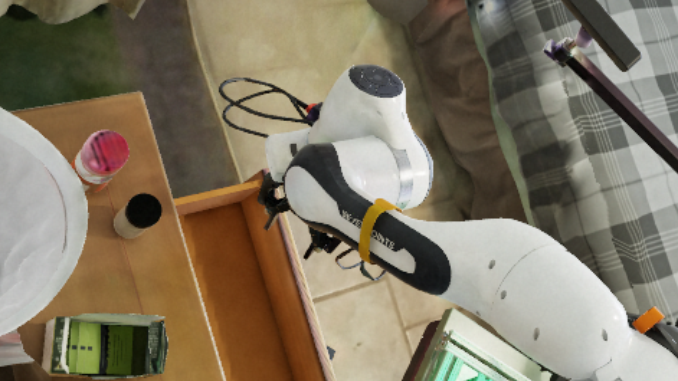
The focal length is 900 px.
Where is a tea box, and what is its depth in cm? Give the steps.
Pixel: (147, 363)
Opposite edges: (43, 346), (168, 346)
Span in the image = 168 - 43 = 125 px
Real span ≈ 15.3 cm
Depth = focal length × real span / span in the image = 900 × 15.3 / 125 = 110.2 cm
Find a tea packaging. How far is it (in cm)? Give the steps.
Pixel: (123, 352)
Opposite edges: (117, 373), (119, 326)
Span in the image = √((119 - 117)² + (373 - 326)²) = 47 px
Real span ≈ 6.1 cm
Depth = focal length × real span / span in the image = 900 × 6.1 / 47 = 116.8 cm
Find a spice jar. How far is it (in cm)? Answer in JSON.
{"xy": [120, 226], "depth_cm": 120.9}
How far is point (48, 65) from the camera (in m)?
2.120
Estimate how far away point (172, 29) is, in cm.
229.7
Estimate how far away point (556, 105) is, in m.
2.084
